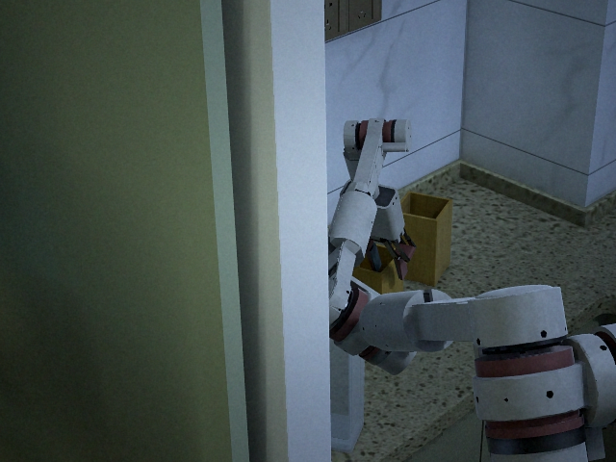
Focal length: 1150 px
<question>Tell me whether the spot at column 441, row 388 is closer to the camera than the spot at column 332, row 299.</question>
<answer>No.</answer>
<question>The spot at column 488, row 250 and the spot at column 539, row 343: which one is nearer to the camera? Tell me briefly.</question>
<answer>Looks like the spot at column 539, row 343.</answer>
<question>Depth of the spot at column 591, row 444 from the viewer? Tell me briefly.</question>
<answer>Looks like 1.04 metres.</answer>
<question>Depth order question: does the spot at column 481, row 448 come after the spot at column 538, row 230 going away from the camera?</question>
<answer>No.</answer>
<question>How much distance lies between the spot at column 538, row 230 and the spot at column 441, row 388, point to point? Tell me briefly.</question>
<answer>0.55 metres</answer>
